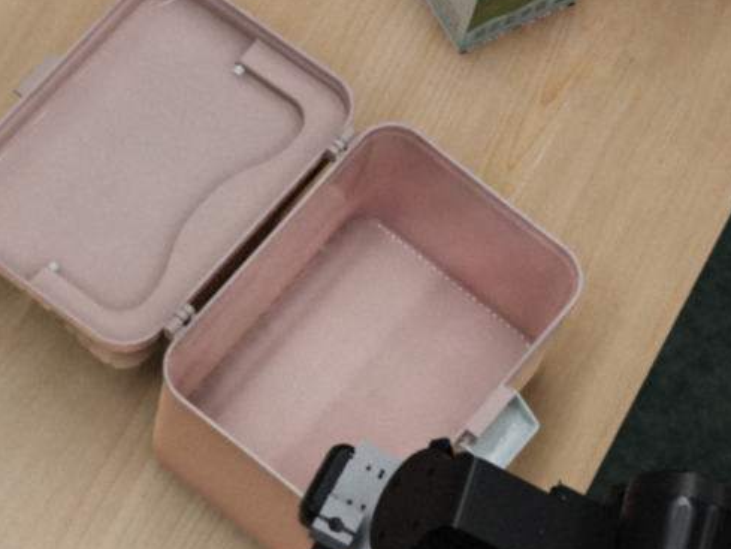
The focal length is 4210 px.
Operator: Is the pink storage box at (374,302) nearer than 5 meters to the camera or not? Answer yes or no.
Robot: yes
Operator: Depth estimate for the surface at (426,145), please. Give it in m.
Robot: about 2.40 meters
Operator: I need the actual distance from the surface at (643,127) to the pink storage box at (374,302), not the on-screen one. Give it in m.
Robot: about 0.21 meters
Operator: In this picture, how far from the camera is the surface at (72,94), in m?
Robot: about 2.43 meters
Operator: Between the surface at (156,123) and the surface at (39,237), what's the distance, in m?
Robot: about 0.10 meters
Operator: Tell me the distance between the surface at (426,145) and the surface at (135,391). Give it in m.
Robot: about 0.23 meters
Operator: Can you tell how far the surface at (156,123) is from the camera, in m?
Robot: about 2.42 meters
